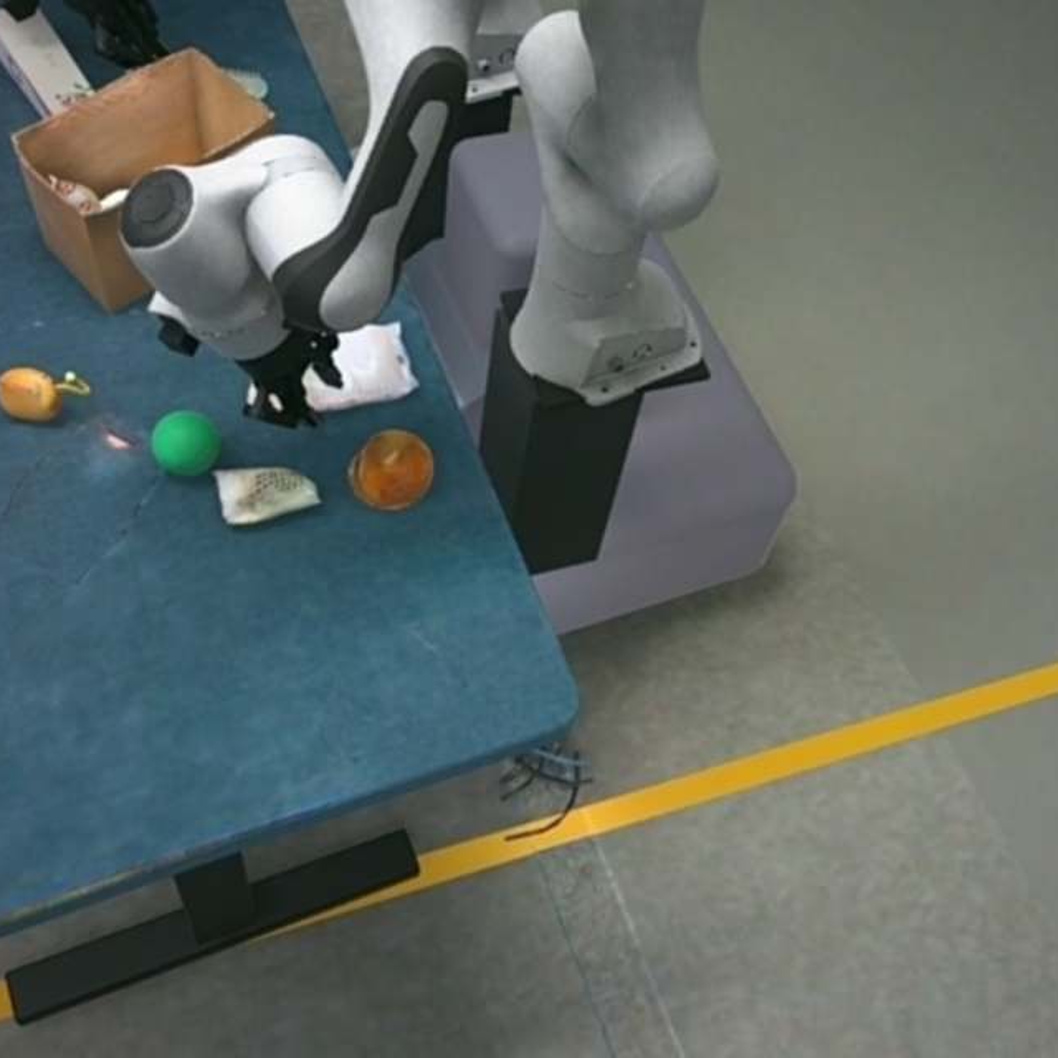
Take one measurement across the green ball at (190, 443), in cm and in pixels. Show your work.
Real span ~ 6.4 cm
Endpoints: (152, 443), (219, 443)
Span in the image = 219 - 152 = 67 px
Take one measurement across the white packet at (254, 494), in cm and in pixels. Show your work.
Real span ~ 9.3 cm
Endpoints: (221, 498), (315, 488)
Span in the image = sqrt((315 - 221)**2 + (498 - 488)**2) = 95 px
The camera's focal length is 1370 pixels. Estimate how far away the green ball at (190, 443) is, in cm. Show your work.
Depth = focal length * real span / span in the image = 1370 * 6.4 / 67 = 130.9 cm
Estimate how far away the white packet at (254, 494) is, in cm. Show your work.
Depth = focal length * real span / span in the image = 1370 * 9.3 / 95 = 134.1 cm
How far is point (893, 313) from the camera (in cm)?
278.7
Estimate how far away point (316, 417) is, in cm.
137.0
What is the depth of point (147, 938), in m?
1.840
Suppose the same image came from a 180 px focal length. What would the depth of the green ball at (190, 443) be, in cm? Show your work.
Depth = focal length * real span / span in the image = 180 * 6.4 / 67 = 17.2 cm
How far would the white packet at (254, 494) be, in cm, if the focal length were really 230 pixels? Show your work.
Depth = focal length * real span / span in the image = 230 * 9.3 / 95 = 22.5 cm
